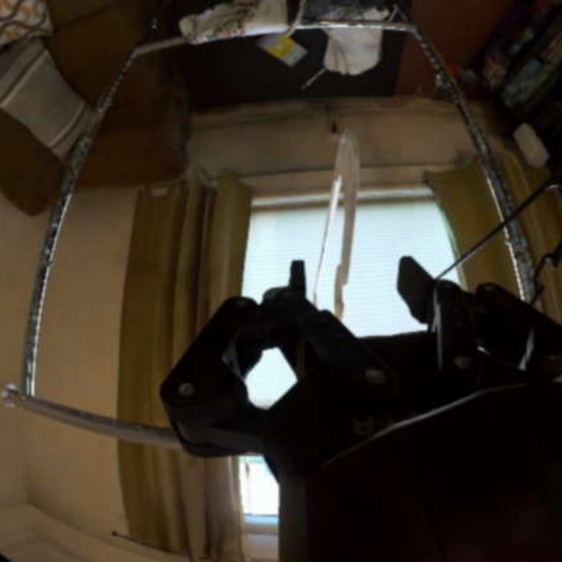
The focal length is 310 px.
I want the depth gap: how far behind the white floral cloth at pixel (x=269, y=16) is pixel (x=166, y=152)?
Around 29.3 inches, I think.

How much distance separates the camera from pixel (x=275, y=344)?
It's roughly 4.8 inches from the lens.

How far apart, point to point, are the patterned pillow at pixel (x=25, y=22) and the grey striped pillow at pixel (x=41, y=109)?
They're about 16.0 inches apart.

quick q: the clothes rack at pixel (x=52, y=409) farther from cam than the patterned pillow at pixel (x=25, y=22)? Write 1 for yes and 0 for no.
0

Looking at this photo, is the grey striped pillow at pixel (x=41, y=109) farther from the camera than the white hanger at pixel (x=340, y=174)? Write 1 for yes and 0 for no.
1

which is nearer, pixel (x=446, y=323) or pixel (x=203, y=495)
Closer: pixel (x=446, y=323)

